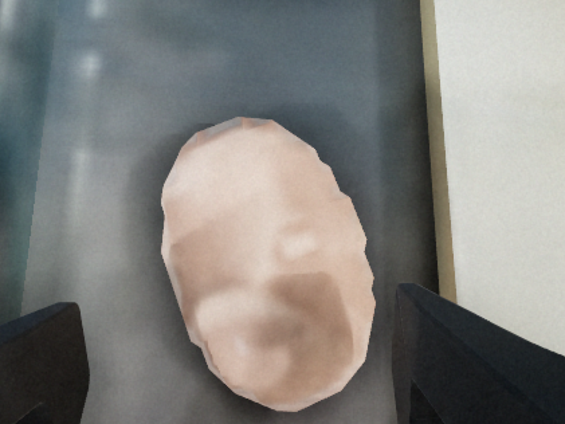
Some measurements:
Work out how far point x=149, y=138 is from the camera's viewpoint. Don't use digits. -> One hundred twenty-eight millimetres
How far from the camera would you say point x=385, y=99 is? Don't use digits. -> One hundred thirty-two millimetres
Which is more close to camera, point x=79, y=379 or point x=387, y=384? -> Point x=79, y=379
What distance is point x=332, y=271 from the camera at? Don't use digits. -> One hundred five millimetres
